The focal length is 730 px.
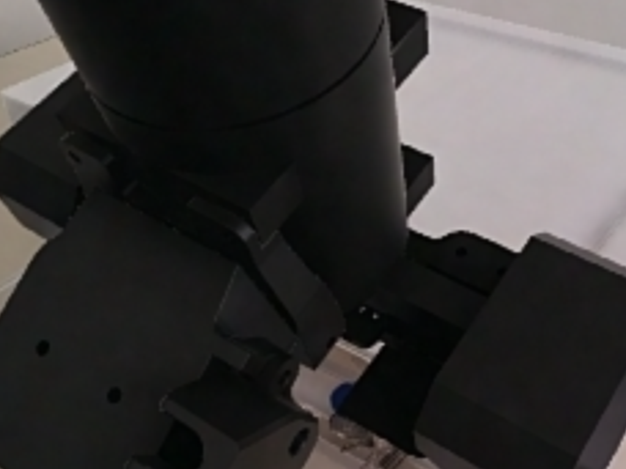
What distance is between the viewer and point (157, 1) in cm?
10.5

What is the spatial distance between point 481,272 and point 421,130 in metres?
0.212

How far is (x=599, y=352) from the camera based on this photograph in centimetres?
14.7

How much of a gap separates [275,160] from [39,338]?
0.202 ft

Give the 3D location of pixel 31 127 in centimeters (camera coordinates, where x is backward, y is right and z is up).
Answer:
(-21.8, -7.7, 2.8)

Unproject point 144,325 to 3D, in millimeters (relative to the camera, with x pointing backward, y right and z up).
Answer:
(-142, -32, -18)

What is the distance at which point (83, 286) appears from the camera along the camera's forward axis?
15.0 cm

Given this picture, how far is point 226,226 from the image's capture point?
0.129 meters

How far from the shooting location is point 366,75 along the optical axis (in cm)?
13.1

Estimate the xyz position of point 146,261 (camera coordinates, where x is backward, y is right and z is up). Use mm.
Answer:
(-146, -32, -6)

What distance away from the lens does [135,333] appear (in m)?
0.142

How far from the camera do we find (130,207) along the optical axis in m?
0.152

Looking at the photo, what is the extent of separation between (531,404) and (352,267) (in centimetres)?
4.9

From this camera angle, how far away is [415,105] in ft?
1.324

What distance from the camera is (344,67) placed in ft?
0.410

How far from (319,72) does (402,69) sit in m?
0.034
